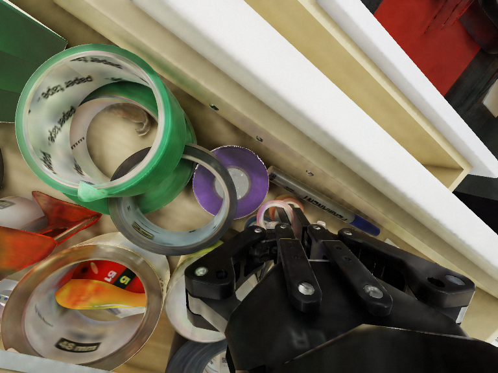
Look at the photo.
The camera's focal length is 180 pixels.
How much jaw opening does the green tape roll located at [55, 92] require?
Approximately 3.5 inches.
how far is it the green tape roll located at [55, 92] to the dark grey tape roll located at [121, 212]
Approximately 3.4 inches.
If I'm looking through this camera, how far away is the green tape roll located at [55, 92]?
Approximately 4.4 inches.
